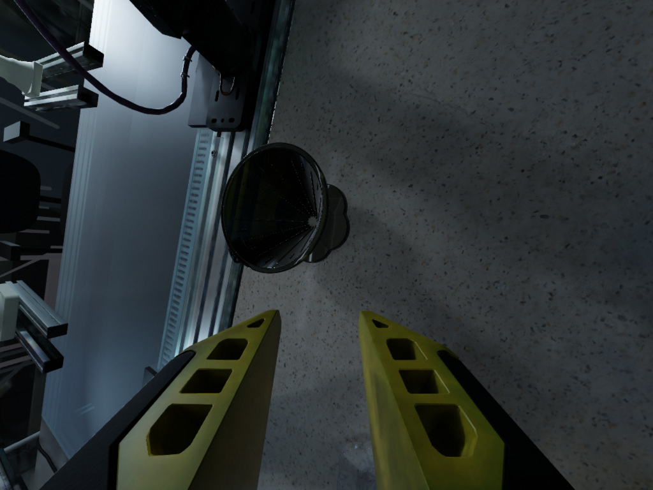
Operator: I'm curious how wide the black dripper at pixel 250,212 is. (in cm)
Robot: The black dripper at pixel 250,212: about 12.2 centimetres.
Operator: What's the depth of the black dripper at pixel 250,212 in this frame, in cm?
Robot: That's 19.1 centimetres.
